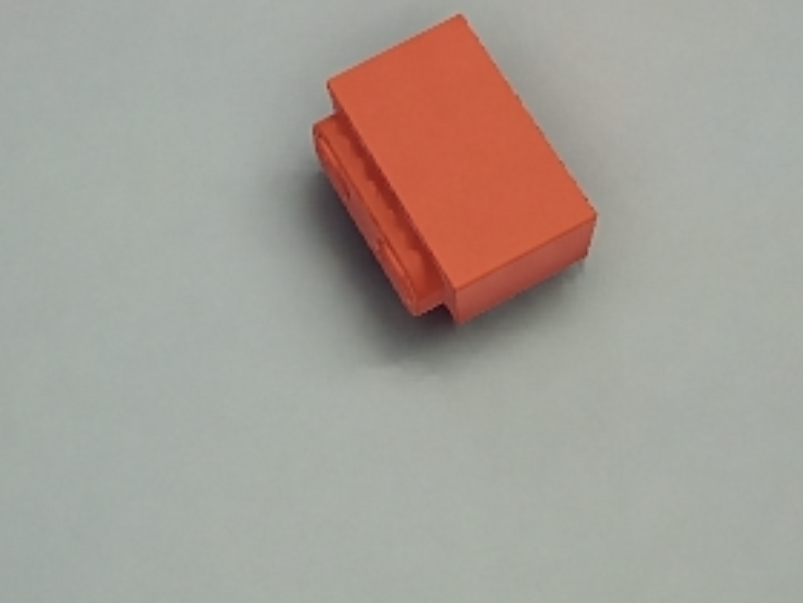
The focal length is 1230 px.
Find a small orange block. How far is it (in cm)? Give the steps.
Position in the image: (440, 159)
Endpoints: (376, 54), (521, 292)
Size in the image = √((521 − 376)² + (292 − 54)²) = 279 px
Physical size ≈ 3.4 cm
Distance = focal length × physical size ÷ size in the image = 1230 × 3.4 ÷ 279 = 15.0 cm
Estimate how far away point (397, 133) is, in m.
0.146
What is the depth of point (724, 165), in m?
0.160
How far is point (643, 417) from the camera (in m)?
0.150
